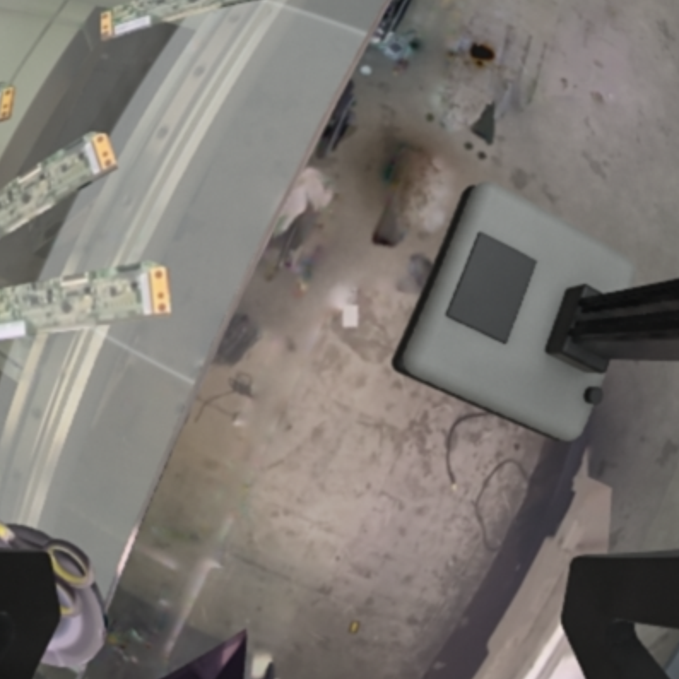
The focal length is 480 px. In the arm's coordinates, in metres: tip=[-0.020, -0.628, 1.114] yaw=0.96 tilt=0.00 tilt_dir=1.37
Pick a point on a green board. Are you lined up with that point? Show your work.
Green board: at (175, 0)
Going straight down, the gripper lands at: (316, 361)
Error right in the picture ≈ -0.115 m
Error up in the picture ≈ 0.315 m
Picture right, in the arm's axes = (cos(yaw), sin(yaw)) = (cos(0.96), sin(0.96)) = (0.574, 0.819)
Picture up, in the arm's axes = (-sin(yaw), cos(yaw)) = (-0.819, 0.574)
Move = error right × picture right + error up × picture up = -0.115 × (0.574, 0.819) + 0.315 × (-0.819, 0.574) = (-0.324, 0.087) m
New position = tip + move = (-0.020, -0.628) + (-0.324, 0.087) = (-0.344, -0.541) m
Distance to move = √((-0.324)² + 0.087²) = 0.335 m
Lined up (within 0.02 m)? 0.335 ≥ 0.02, so no
